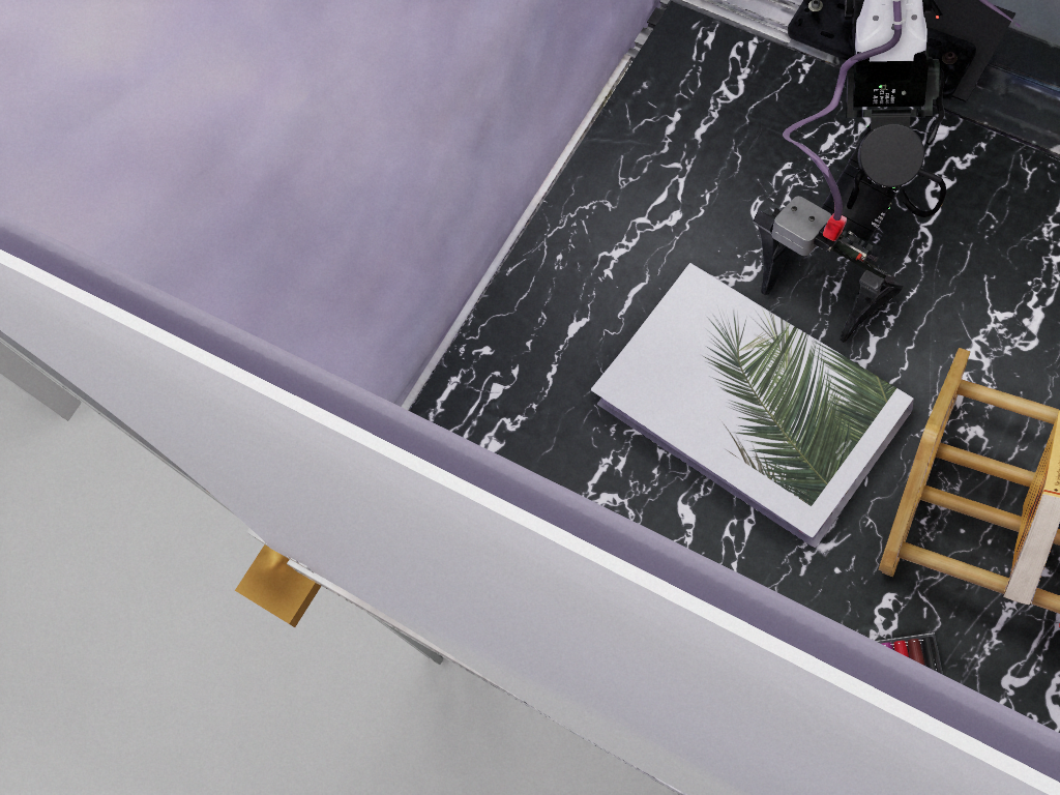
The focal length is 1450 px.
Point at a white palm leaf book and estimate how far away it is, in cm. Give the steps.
Location: (702, 365)
Edge pixels: (640, 326), (866, 475)
Apparent span = sqrt((866 - 640)^2 + (475 - 326)^2) = 271 px
Physical span ≈ 27.5 cm
Distance from the camera = focal length * physical span / apparent span = 1450 * 27.5 / 271 = 147.1 cm
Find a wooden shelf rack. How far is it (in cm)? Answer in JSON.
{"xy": [945, 405], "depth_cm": 123.8}
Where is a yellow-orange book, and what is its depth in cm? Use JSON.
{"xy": [1041, 497], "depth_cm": 120.0}
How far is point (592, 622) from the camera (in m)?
0.726
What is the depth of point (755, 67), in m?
1.628
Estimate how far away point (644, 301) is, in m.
1.552
